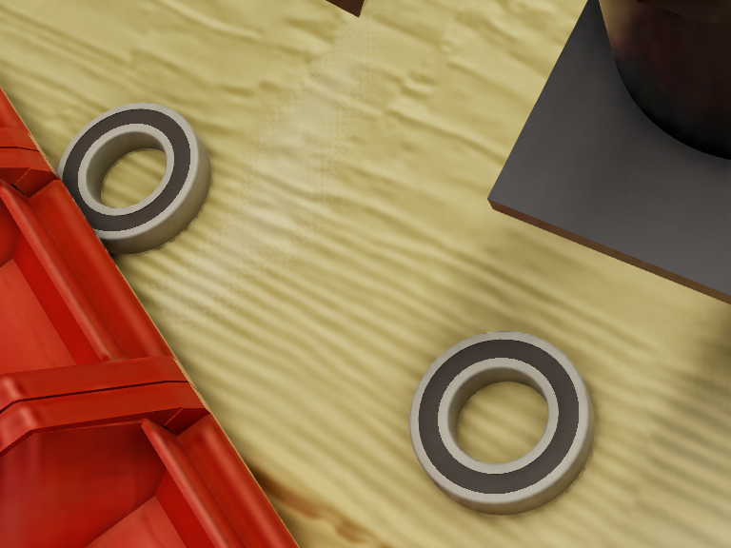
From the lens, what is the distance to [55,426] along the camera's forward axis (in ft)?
1.33

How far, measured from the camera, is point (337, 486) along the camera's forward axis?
450 millimetres

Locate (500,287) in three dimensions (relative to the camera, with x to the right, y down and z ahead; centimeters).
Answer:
(4.3, 0.4, 46.3)

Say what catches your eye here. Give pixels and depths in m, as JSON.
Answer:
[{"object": "silver black bearing", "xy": [156, 219], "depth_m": 0.494}]

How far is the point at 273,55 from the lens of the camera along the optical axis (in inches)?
20.72

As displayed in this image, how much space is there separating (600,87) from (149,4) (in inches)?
12.63

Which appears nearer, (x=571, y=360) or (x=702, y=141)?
(x=702, y=141)

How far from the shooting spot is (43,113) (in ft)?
1.78

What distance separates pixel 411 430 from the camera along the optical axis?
437 mm

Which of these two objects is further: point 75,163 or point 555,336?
point 75,163

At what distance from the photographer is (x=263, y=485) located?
0.46 metres

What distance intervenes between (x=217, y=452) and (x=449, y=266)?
97mm

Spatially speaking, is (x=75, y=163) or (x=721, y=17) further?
(x=75, y=163)

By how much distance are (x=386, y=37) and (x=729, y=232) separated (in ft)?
0.93

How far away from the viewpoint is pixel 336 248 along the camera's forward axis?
48.6 centimetres

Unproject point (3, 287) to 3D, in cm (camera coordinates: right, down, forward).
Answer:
(-12.9, 0.5, 51.2)

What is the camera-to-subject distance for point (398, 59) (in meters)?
0.51

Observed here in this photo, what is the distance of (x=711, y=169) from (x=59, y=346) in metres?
0.30
